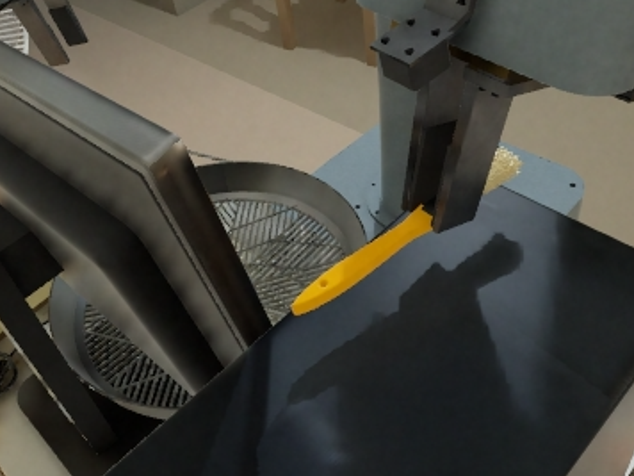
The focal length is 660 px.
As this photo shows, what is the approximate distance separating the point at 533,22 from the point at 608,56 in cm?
3.2

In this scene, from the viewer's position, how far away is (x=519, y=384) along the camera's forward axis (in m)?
0.337

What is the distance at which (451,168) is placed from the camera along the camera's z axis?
345 mm

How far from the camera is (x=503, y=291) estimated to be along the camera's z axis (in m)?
0.378

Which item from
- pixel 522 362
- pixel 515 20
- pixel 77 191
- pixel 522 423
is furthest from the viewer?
pixel 77 191

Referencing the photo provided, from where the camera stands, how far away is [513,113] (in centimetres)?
215.1

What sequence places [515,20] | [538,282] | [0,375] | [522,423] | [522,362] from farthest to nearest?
[0,375] > [538,282] > [522,362] > [522,423] > [515,20]

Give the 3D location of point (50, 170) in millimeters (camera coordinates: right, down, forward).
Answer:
(-178, -45, 431)

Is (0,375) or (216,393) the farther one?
(0,375)

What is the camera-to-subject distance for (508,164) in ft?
1.288

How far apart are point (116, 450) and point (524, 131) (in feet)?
5.621

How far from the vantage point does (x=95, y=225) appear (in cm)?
39.0

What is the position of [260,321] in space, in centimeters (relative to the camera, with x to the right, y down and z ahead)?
(-3.4, 4.9, 39.3)

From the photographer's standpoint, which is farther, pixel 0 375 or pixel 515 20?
pixel 0 375

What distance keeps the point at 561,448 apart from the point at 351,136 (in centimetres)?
190.7

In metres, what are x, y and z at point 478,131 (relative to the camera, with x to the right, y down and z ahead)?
(0.080, -0.054, 0.335)

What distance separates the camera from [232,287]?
356mm

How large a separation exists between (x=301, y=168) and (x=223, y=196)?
1172mm

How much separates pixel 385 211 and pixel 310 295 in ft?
3.449

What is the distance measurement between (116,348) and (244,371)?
45.8 cm

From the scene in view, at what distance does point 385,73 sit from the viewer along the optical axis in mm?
312

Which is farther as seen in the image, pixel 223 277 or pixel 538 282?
pixel 538 282

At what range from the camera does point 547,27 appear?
269 millimetres
